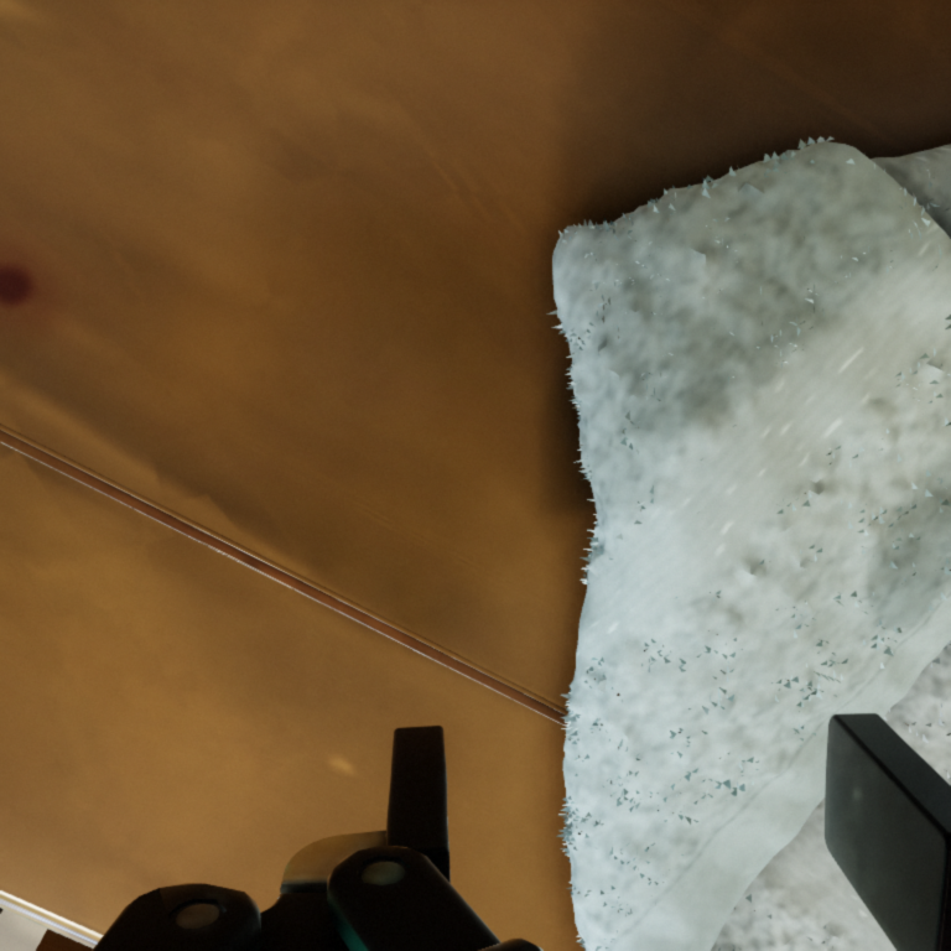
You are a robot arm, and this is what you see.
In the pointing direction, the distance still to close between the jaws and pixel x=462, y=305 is 3.8 centimeters.
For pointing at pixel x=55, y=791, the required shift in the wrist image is down.
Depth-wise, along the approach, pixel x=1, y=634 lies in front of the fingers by 3.7 centimeters.
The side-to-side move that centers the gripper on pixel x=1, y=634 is 10.8 centimeters left.
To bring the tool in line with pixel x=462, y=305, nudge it left.
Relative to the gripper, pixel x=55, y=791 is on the left.
